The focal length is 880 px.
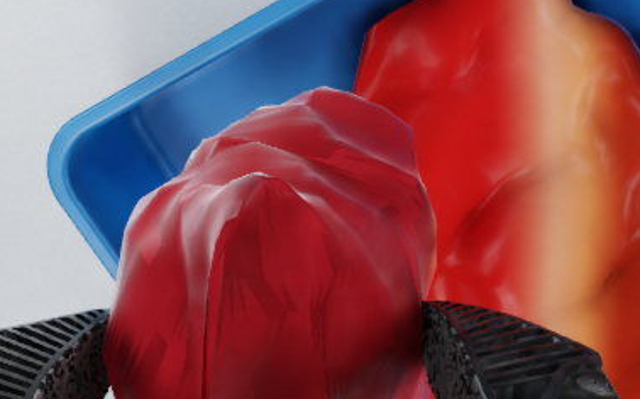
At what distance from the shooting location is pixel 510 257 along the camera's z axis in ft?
0.972

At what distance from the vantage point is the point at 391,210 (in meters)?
0.193

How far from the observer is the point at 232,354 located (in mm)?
153

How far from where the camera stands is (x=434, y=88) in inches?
11.83

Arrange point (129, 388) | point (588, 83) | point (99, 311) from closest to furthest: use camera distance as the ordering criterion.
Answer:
point (129, 388)
point (99, 311)
point (588, 83)

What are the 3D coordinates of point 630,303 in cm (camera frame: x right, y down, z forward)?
(10.5, 3.5, 30.1)

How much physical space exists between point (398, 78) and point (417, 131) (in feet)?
0.071

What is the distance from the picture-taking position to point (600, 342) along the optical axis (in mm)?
306

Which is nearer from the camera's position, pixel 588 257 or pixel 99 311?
pixel 99 311

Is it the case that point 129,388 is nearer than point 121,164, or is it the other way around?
point 129,388

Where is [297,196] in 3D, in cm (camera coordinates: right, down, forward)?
(-0.4, 0.0, 15.5)

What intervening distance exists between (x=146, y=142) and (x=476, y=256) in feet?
0.421

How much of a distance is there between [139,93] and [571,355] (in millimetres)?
145

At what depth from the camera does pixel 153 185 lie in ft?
1.057

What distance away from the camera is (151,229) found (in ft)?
0.595

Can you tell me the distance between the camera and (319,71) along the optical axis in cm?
32.3

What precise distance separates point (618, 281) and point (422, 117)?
3.41 inches
